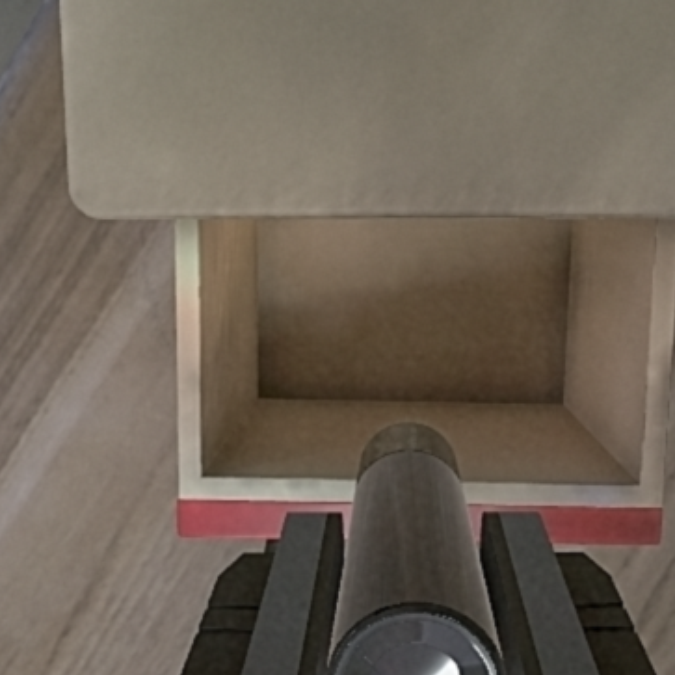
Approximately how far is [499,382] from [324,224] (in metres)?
0.078

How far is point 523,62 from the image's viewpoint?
169mm

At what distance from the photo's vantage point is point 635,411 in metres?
0.197

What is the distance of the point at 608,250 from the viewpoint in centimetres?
22.3

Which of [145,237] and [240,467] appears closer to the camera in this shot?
[240,467]

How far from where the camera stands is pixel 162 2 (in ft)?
0.566

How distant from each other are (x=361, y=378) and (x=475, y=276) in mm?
50

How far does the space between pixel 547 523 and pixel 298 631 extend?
0.126 meters

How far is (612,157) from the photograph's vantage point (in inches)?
6.71

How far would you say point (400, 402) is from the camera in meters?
0.279

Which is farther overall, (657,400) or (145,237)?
(145,237)

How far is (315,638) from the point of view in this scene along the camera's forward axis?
0.080 metres

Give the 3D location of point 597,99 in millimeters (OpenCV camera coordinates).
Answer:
(54, -49, 169)

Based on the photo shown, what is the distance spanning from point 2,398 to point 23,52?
0.386 feet

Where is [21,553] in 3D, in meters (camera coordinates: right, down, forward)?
(-0.112, 0.077, 0.309)

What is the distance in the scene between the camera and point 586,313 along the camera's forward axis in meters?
0.247

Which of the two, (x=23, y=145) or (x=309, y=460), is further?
(x=23, y=145)
